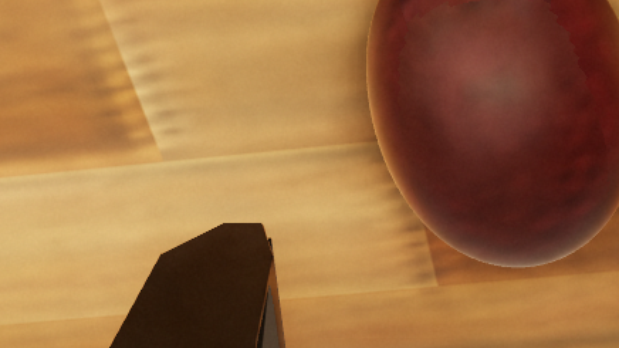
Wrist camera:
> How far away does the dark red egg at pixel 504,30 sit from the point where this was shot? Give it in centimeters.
15.1
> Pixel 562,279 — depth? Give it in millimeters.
192
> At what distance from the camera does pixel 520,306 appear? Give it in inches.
7.7
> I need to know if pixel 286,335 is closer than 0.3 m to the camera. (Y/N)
Y
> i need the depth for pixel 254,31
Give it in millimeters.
168
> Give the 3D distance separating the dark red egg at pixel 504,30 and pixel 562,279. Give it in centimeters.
5.2
